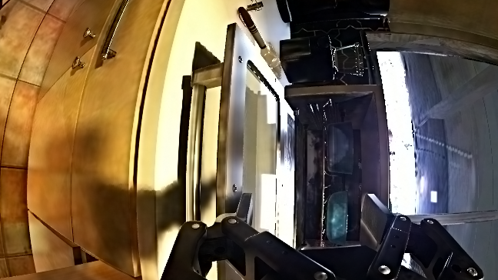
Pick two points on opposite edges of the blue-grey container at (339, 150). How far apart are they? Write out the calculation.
Real size ≈ 4.9 cm
Opposite edges: (326, 149), (353, 149)
Size in the image = 353 - 326 = 27 px
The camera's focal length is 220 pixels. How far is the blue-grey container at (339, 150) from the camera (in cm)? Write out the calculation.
Depth = focal length · real size / size in the image = 220 · 4.9 / 27 = 39.9 cm
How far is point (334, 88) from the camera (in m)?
0.346
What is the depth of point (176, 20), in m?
0.209
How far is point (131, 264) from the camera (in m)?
0.208
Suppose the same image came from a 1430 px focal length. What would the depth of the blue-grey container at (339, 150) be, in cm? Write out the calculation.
Depth = focal length · real size / size in the image = 1430 · 4.9 / 27 = 259.5 cm
